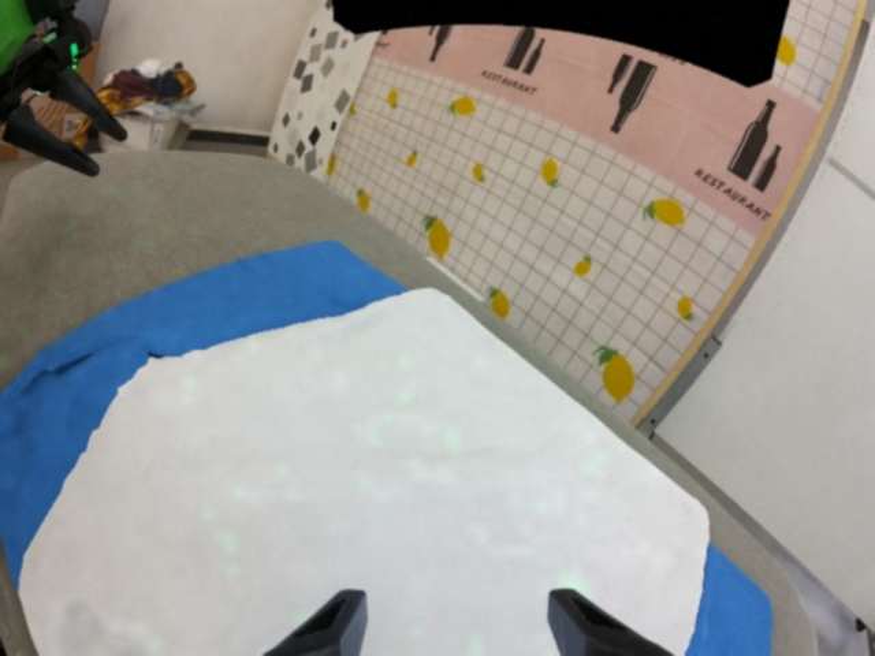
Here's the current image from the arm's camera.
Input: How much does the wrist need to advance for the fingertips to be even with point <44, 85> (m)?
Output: ~0.07 metres
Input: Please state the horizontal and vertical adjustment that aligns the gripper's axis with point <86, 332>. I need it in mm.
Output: 218 millimetres to the left, 67 millimetres up
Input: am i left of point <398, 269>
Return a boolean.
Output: false
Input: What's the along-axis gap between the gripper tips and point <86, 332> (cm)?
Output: ~11 centimetres
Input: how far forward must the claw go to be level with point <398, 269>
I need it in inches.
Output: ~13 inches
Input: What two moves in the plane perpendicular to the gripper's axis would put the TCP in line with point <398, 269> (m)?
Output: 0.05 metres to the left, 0.16 metres up
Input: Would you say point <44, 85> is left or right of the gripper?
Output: left
